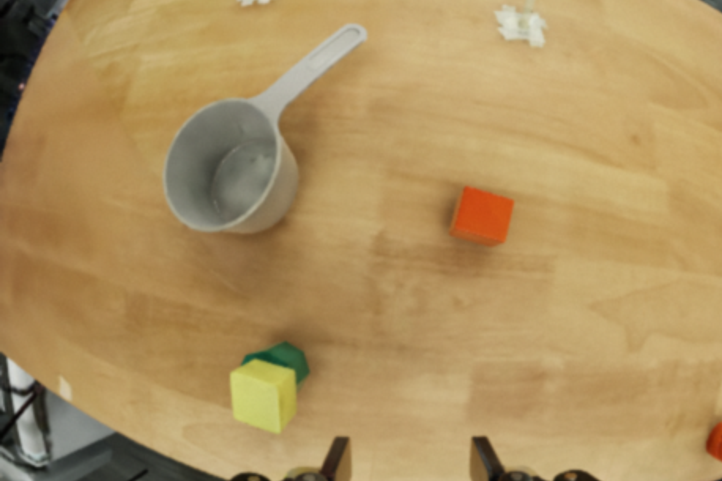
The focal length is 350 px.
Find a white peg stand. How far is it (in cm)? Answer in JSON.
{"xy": [517, 24], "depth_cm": 25.7}
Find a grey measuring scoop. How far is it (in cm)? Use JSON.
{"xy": [257, 174], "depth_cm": 24.6}
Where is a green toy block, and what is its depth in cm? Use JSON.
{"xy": [282, 355], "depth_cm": 20.6}
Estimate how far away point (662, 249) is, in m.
0.241
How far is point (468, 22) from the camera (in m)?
0.261
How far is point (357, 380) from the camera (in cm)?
23.3
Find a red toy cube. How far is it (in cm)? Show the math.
Pixel: (473, 219)
Edge pixels: (454, 209), (508, 225)
Span in pixels = √((508 − 454)² + (225 − 209)²) = 56 px
Actual span ≈ 3.5 cm
Distance from the camera = focal length × actual span ÷ span in pixels = 350 × 3.5 ÷ 56 = 21.9 cm
